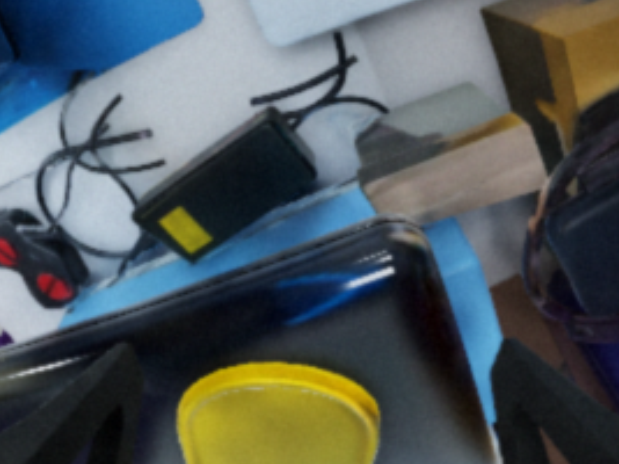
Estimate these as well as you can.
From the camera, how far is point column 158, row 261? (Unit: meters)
Roughly 0.323 m.

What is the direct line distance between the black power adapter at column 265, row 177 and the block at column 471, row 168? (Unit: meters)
0.117 m or so.

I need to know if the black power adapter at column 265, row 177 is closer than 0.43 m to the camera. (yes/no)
yes

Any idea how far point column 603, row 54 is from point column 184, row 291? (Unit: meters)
Around 0.202 m, point to point.

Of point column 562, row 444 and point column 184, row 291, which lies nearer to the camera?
Looks like point column 562, row 444.

